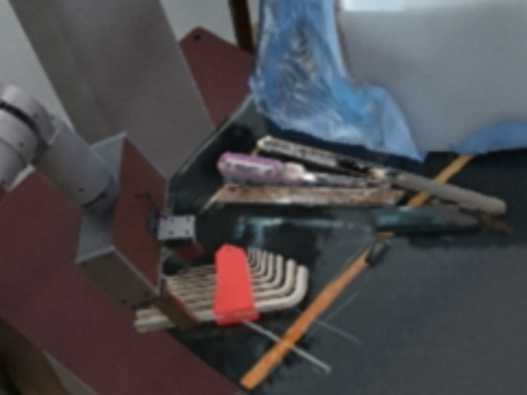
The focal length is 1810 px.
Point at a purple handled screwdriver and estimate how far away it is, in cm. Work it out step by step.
Location: (231, 161)
Edge pixels: (217, 162), (388, 190)
Size in pixels = sqrt((388 - 217)**2 + (190 - 162)**2) = 173 px
Actual size ~ 19.4 cm
Distance from the camera = focal length * actual size / size in pixels = 1810 * 19.4 / 173 = 203.0 cm
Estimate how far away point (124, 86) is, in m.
2.337
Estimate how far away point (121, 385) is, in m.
2.486
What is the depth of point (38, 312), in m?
2.623
